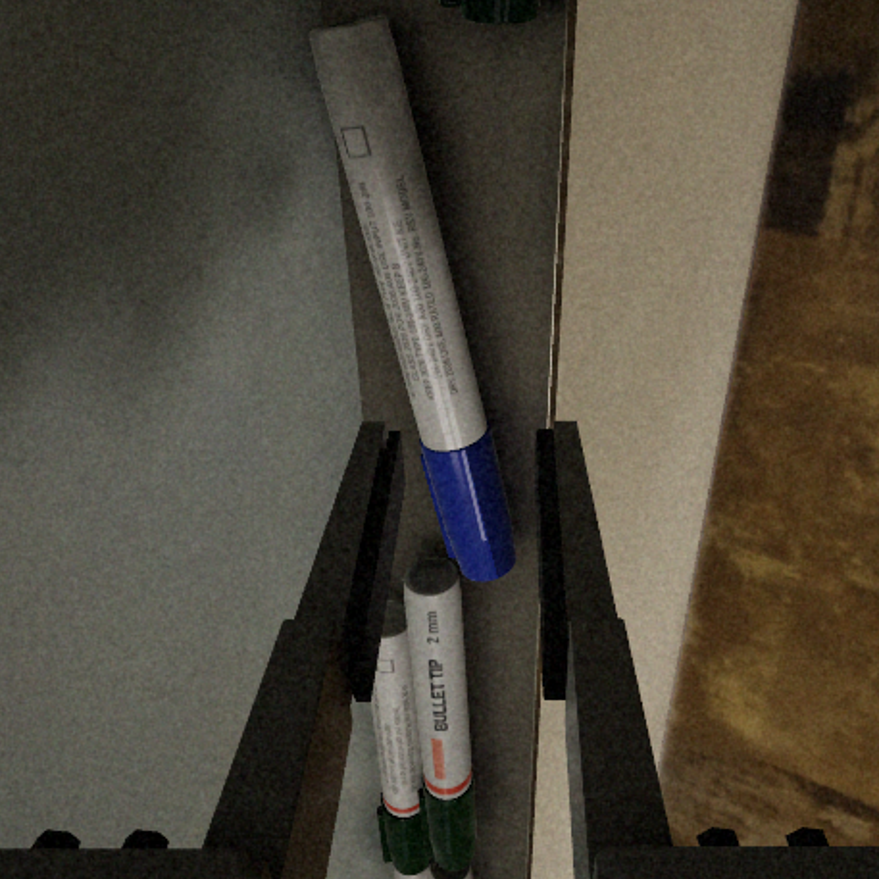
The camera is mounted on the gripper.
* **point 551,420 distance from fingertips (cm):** 5.4
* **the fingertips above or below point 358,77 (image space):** below
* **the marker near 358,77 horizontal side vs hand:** left
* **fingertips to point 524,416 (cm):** 6.0
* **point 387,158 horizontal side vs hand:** left
